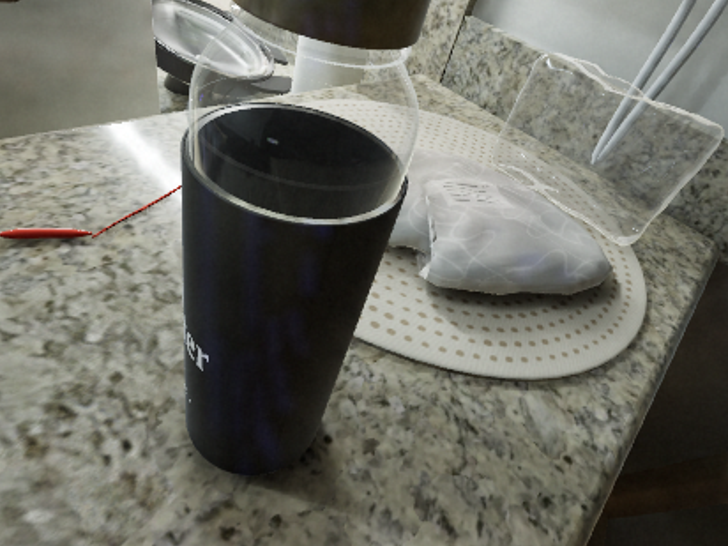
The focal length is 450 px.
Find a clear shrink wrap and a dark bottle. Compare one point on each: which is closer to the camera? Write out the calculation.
Clear shrink wrap: pixel (617, 133), depth ≈ 42.3 cm
Dark bottle: pixel (295, 106), depth ≈ 10.5 cm
Comparison: 10.5 < 42.3
Closer to the camera: dark bottle
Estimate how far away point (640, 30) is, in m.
0.539
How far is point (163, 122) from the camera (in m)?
0.446
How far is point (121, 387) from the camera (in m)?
0.243
